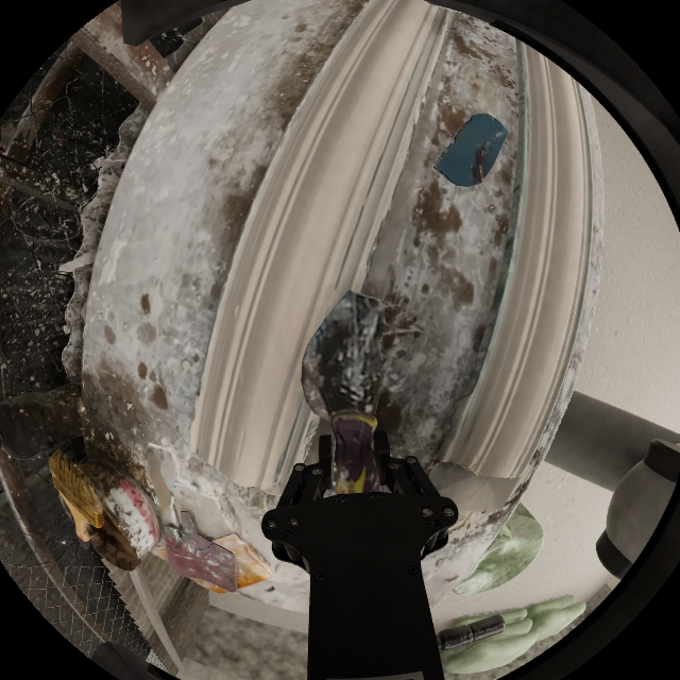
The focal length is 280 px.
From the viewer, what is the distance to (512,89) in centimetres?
18.6

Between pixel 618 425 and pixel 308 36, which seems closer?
pixel 308 36

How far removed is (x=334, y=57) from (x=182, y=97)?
0.590ft

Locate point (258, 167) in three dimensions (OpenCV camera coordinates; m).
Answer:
(-0.073, -0.156, 0.211)

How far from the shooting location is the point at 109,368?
241 mm

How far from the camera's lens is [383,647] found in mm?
50

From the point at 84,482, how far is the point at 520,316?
44.2 cm

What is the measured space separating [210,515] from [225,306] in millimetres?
241

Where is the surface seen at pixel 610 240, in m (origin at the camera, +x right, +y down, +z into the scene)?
(1.350, -0.496, 0.863)

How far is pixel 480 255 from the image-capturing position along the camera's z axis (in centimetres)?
21.3

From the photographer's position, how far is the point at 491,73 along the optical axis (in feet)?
0.605

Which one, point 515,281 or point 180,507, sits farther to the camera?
point 180,507

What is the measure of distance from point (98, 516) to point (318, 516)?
28.6cm

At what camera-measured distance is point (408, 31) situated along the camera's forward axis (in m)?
0.161

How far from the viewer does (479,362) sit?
0.216 m

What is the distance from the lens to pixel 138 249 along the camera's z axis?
0.735 ft
